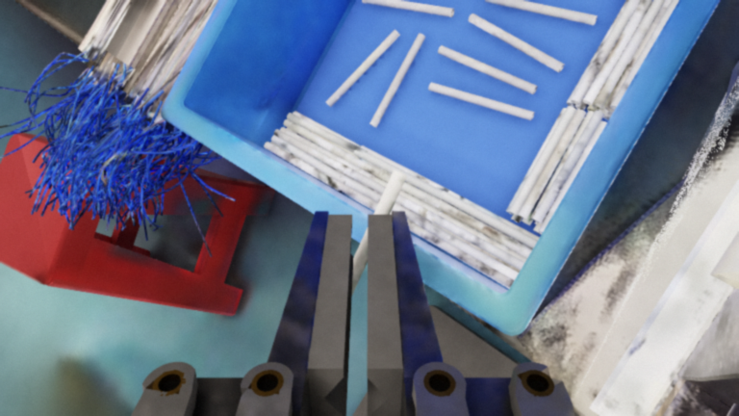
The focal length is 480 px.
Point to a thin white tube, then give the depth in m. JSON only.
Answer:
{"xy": [396, 181], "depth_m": 0.156}

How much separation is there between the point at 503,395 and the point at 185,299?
3.384 ft

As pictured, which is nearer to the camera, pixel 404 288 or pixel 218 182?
pixel 404 288

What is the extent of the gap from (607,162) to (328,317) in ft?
0.377

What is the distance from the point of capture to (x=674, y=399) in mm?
202

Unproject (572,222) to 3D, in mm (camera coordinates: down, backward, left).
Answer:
(5, -169, -71)

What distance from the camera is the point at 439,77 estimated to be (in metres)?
0.287

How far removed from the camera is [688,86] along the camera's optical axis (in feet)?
0.800

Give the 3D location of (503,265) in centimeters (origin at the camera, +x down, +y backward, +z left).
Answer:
(2.9, -24.4, -6.8)

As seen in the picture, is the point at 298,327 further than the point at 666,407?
No

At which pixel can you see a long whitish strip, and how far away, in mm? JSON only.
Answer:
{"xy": [166, 33], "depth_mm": 312}

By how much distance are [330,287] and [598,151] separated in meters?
0.109

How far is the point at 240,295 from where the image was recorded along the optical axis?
1163mm

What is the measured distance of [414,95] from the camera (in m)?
0.291

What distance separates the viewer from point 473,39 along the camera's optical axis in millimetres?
283

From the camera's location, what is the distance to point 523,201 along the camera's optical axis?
250mm

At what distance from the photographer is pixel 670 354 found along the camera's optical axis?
211 millimetres

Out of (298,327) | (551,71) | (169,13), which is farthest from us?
(169,13)

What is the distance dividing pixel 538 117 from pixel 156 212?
0.255 m

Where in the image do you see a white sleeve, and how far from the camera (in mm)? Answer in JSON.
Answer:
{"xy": [500, 33], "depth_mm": 273}
